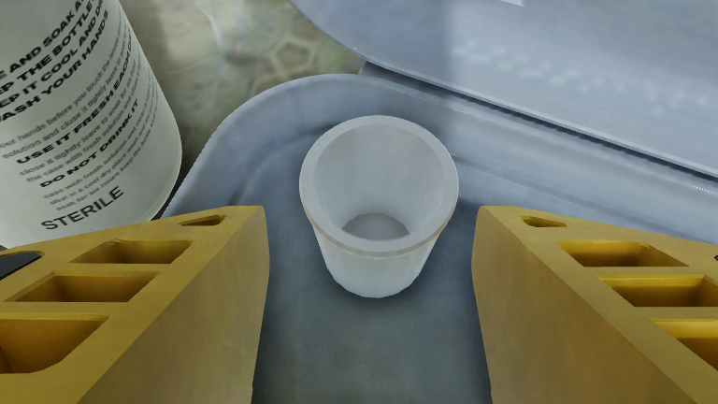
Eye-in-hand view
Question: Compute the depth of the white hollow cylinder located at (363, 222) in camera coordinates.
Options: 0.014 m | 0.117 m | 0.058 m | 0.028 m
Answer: 0.117 m

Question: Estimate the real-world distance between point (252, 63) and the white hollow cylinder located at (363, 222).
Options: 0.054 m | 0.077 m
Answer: 0.054 m

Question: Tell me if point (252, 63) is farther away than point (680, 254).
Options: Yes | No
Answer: Yes

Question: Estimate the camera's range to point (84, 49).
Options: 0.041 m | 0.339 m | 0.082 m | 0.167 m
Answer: 0.082 m

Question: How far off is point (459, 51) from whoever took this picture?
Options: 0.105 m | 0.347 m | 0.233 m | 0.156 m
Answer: 0.105 m

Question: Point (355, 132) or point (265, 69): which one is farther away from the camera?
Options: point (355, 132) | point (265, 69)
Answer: point (265, 69)

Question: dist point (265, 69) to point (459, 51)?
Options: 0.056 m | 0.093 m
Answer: 0.056 m

